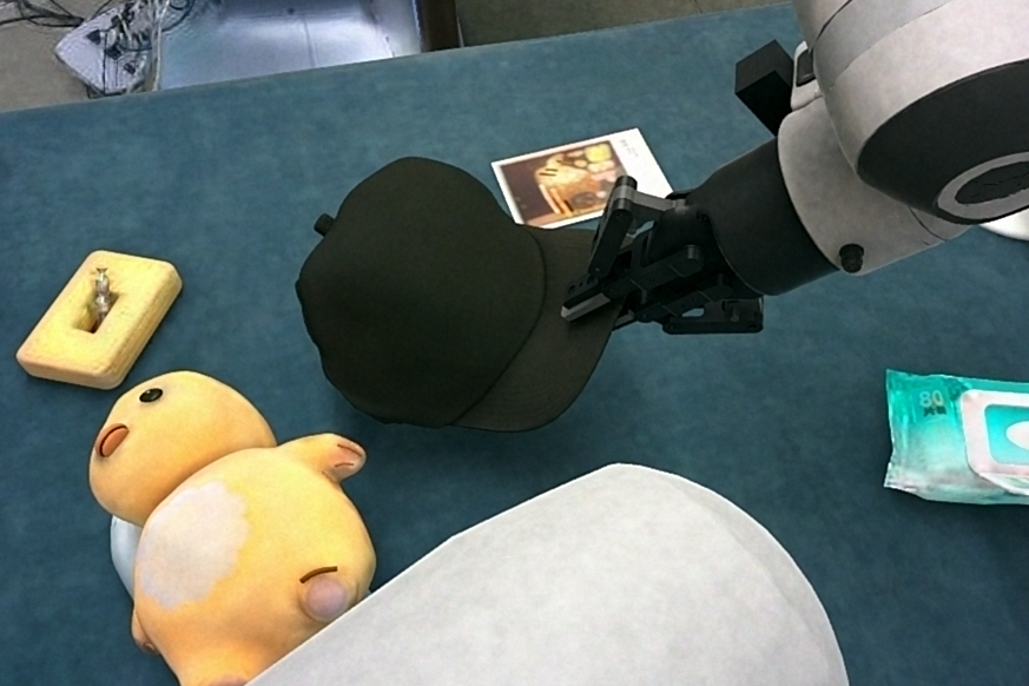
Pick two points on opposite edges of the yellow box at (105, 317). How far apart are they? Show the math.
Physical span: about 11.4 cm
Endpoints: (59, 380), (149, 259)
Span in the image = sqrt((149 - 59)^2 + (380 - 259)^2) = 151 px
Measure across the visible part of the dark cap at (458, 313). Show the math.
Physical span: about 18.6 cm
Endpoints: (316, 247), (591, 374)
Span in the image = sqrt((591 - 316)^2 + (374 - 247)^2) = 303 px
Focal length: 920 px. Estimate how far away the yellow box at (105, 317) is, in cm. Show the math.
Distance from the camera = focal length * physical span / span in the image = 920 * 11.4 / 151 = 69.5 cm
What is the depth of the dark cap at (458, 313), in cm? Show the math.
Distance from the camera = focal length * physical span / span in the image = 920 * 18.6 / 303 = 56.5 cm
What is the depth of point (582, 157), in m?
0.834
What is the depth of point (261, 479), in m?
0.494
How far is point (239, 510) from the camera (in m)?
0.478
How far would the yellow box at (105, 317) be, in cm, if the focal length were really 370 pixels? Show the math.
Distance from the camera = focal length * physical span / span in the image = 370 * 11.4 / 151 = 27.9 cm
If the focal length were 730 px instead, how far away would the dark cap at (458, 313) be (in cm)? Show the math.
Distance from the camera = focal length * physical span / span in the image = 730 * 18.6 / 303 = 44.8 cm
